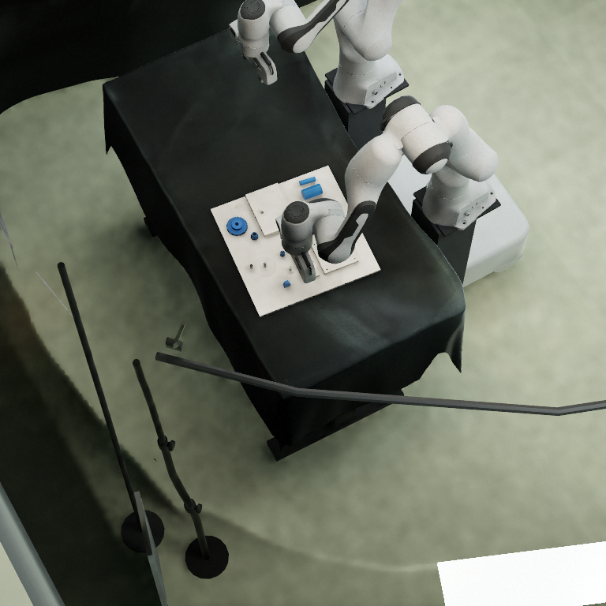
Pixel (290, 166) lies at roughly four hundred seventy-two centimetres from the camera.
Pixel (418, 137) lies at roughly four hundred one centimetres from the camera.
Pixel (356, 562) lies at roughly four hundred ninety-six centimetres from the camera.
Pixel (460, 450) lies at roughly five hundred twelve centimetres from the camera.
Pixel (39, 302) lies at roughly five hundred thirty-five centimetres from the camera.
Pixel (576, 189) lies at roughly five hundred fifty-five centimetres from the camera.
